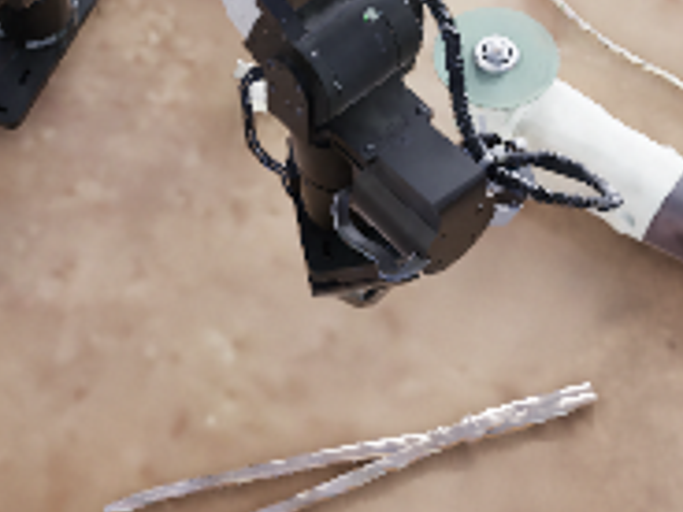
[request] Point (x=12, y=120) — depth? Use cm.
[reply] 114.8 cm
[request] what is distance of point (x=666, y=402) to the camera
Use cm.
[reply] 108.3 cm
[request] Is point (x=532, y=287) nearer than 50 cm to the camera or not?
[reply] no
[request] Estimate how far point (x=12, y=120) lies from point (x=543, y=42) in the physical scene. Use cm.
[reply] 41.1 cm
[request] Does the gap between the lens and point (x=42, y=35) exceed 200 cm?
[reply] no
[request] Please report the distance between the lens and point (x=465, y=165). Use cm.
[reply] 79.4 cm
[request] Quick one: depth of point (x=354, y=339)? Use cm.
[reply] 109.4 cm
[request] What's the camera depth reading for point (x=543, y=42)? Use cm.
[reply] 111.8 cm
